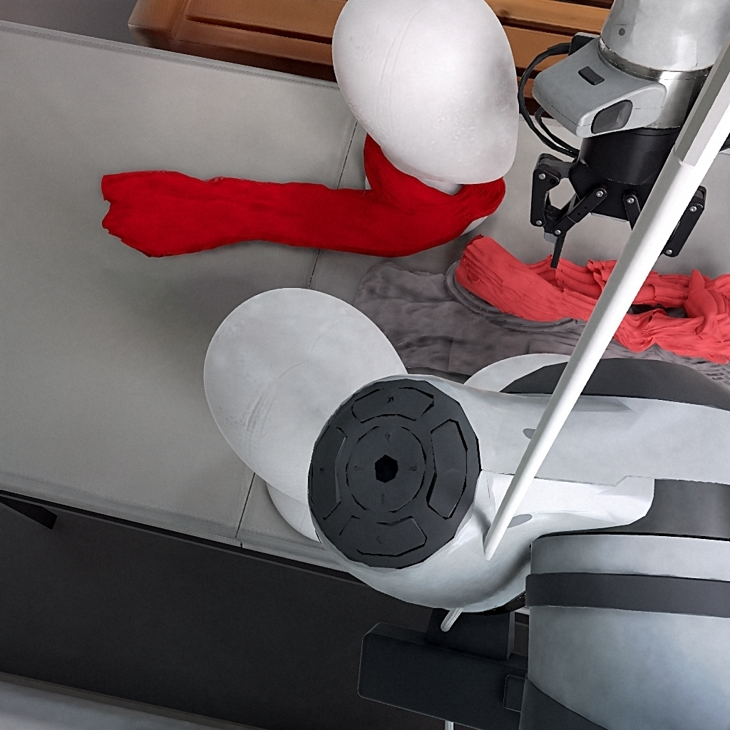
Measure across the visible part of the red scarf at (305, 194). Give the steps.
Real span: about 48.5 cm
Edges: (102, 194), (504, 195)
Span in the image = sqrt((504 - 102)^2 + (195 - 194)^2) = 402 px
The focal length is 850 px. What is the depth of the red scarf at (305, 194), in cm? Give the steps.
Depth = focal length * real span / span in the image = 850 * 48.5 / 402 = 102.5 cm
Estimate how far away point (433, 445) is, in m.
0.29
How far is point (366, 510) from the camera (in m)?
0.30
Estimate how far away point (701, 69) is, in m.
0.59
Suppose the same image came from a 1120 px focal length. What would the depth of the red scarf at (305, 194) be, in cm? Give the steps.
Depth = focal length * real span / span in the image = 1120 * 48.5 / 402 = 135.1 cm
